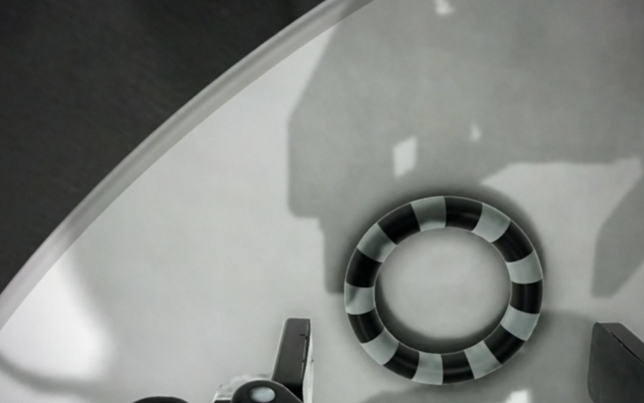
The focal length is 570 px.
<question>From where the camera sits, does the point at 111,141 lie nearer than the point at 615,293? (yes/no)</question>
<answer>No</answer>
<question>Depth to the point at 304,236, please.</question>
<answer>About 17.8 centimeters</answer>
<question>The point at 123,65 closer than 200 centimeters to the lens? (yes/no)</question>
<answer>Yes</answer>
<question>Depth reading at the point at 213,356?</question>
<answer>About 18.8 centimeters</answer>
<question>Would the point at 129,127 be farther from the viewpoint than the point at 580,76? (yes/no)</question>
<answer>Yes</answer>
